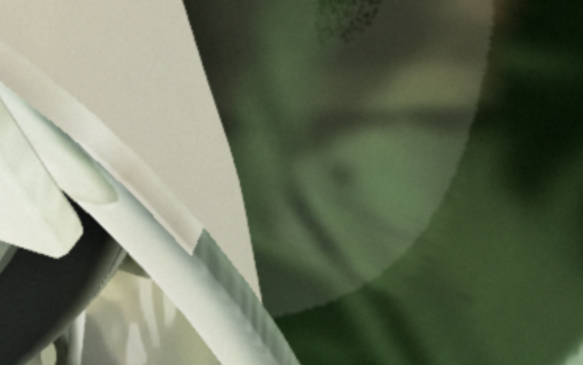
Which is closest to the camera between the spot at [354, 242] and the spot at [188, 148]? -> The spot at [188, 148].
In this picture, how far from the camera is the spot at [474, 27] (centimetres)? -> Estimated at 11.8 centimeters.
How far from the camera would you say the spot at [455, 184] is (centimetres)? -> Roughly 13.0 centimeters.
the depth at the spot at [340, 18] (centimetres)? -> The camera is 12.1 centimeters from the spot at [340, 18].
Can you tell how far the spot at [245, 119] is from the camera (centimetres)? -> Estimated at 13.2 centimeters.
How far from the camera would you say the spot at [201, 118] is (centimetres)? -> Somewhere near 10.1 centimeters.
